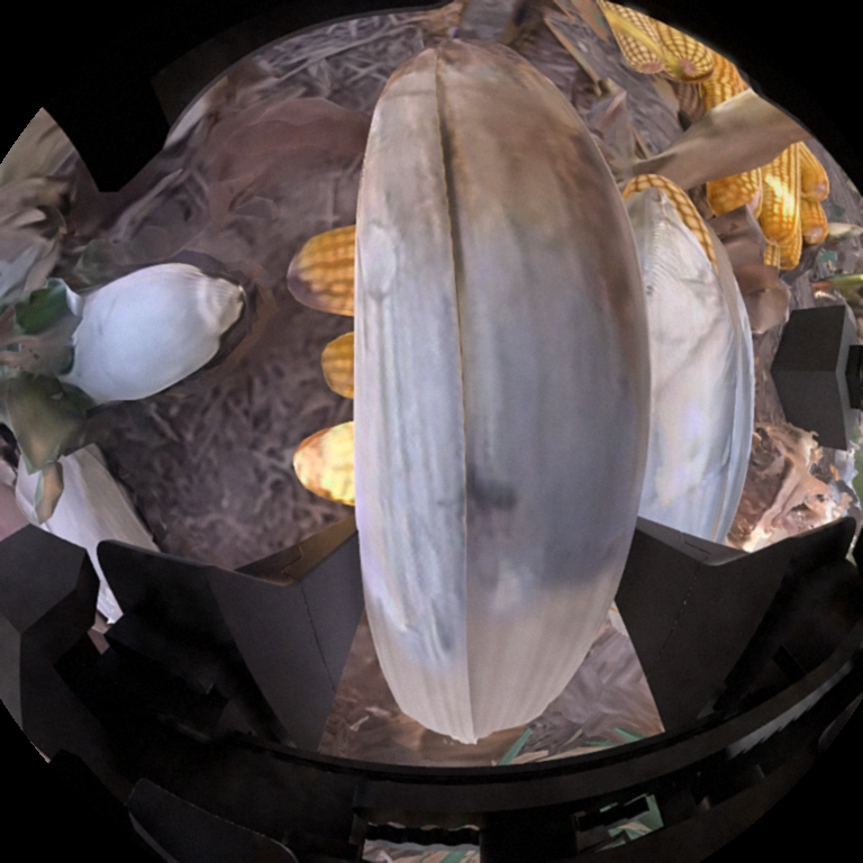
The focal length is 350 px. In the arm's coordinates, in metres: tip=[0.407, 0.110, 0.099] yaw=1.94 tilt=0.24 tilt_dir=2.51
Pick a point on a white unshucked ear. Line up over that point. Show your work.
White unshucked ear: pixel (171, 338)
Going straight down, the gripper lands at: (467, 504)
Gap right in the image: about -0.117 m
Gap up in the image: about 0.067 m
Image right, in the arm's axes = (cos(yaw), sin(yaw)) = (cos(1.94), sin(1.94)) = (-0.361, 0.933)
Image up, in the arm's axes = (-sin(yaw), cos(yaw)) = (-0.933, -0.361)
Move = gap right * image right + gap up * image up = -0.117 * (-0.361, 0.933) + 0.067 * (-0.933, -0.361) = (-0.020, -0.133) m
New position = tip + move = (0.407, 0.110) + (-0.020, -0.133) = (0.387, -0.023) m
Length of the move = sqrt((-0.020)^2 + (-0.133)^2) = 0.134 m
Already lined up (within 0.02 m)? 0.134 >= 0.02, so no
